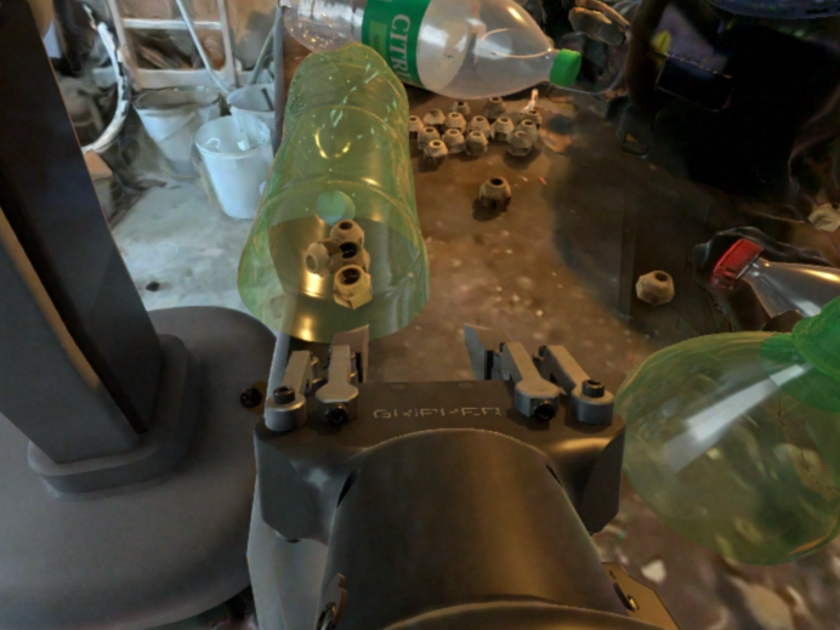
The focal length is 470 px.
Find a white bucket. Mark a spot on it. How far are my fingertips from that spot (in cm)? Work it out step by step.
Where the fingertips would meet: at (415, 327), depth ~ 23.3 cm
White bucket: at (230, 176), depth ~ 144.1 cm
Forward = object depth - fingertip depth = 144.1 - 23.3 = 120.8 cm
Right of the fingertips ~ -51.5 cm
Down from the fingertips ~ -34.4 cm
Distance = sqrt(forward**2 + right**2 + down**2) = sqrt(120.8**2 + (-51.5)**2 + (-34.4)**2) = 135.8 cm
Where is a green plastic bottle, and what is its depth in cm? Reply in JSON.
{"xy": [369, 174], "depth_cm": 25.7}
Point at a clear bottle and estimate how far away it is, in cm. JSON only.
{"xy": [442, 39], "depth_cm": 43.4}
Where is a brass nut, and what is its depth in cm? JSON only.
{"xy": [497, 197], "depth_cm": 37.8}
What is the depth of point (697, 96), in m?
0.370
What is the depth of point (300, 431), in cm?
11.4
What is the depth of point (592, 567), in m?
0.064
